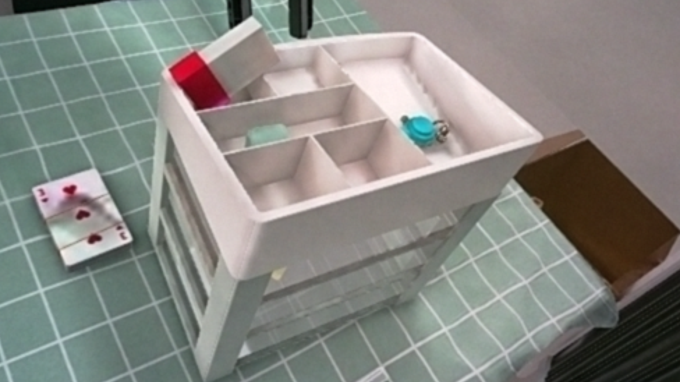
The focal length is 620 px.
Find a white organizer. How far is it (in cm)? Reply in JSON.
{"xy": [328, 208], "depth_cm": 33.2}
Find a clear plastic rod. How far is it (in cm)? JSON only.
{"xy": [375, 379], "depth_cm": 52.3}
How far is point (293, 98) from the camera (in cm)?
40.7
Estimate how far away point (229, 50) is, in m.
0.388
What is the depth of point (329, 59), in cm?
45.0
